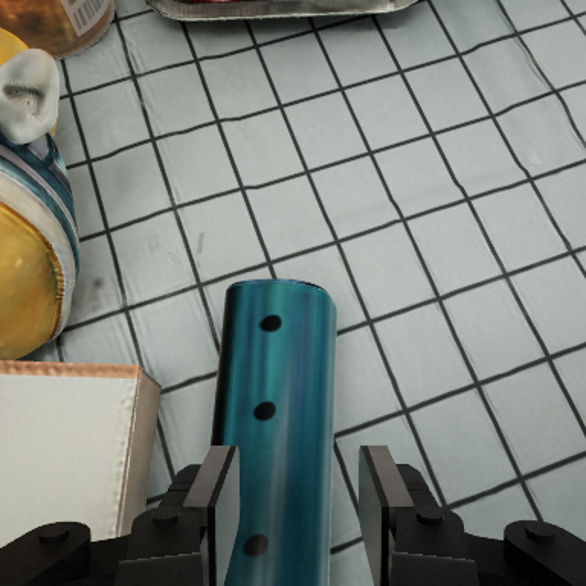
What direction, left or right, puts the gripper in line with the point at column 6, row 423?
left
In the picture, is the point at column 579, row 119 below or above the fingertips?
above
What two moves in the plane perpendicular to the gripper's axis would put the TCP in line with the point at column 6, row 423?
11.9 cm left / 1.2 cm down
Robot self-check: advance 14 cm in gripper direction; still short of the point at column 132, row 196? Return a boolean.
true
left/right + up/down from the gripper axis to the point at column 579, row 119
15.8 cm right / 12.8 cm up
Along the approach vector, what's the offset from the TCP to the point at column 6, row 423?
about 9.0 cm
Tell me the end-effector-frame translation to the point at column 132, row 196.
9.2 cm left / 8.4 cm up / 18.2 cm forward
